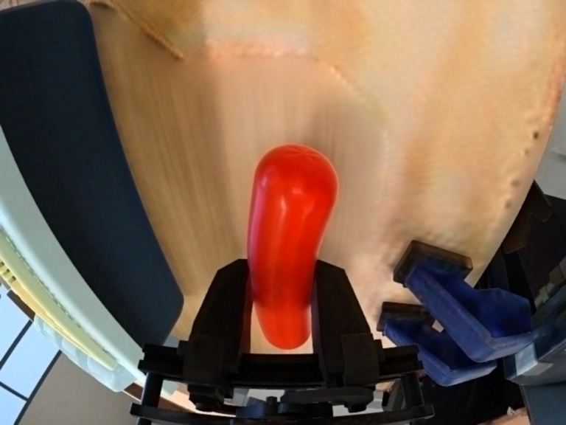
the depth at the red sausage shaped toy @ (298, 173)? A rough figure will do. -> approximately 0.08 m
